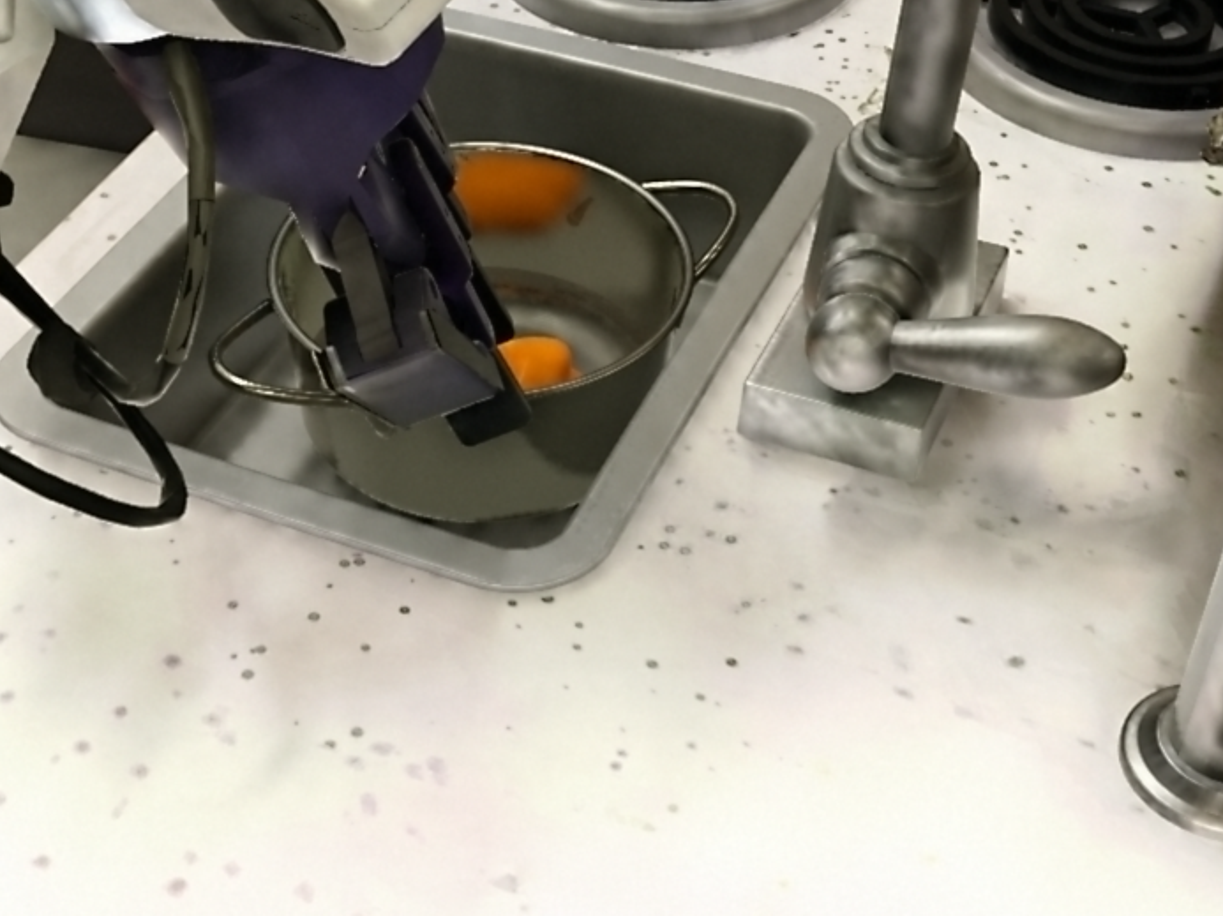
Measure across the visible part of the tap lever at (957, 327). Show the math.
True size ≈ 7.2 cm
Edges: (810, 321), (1106, 335)
Size in the image = sqrt((1106 - 810)^2 + (335 - 321)^2) = 296 px
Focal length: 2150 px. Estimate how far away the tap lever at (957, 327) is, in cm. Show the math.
Distance from the camera = focal length * true size / size in the image = 2150 * 7.2 / 296 = 52.3 cm
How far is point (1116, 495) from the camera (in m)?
0.567
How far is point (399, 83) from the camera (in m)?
0.488
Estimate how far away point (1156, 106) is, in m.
0.687
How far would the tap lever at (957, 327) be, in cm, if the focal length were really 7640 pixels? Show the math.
Distance from the camera = focal length * true size / size in the image = 7640 * 7.2 / 296 = 185.8 cm
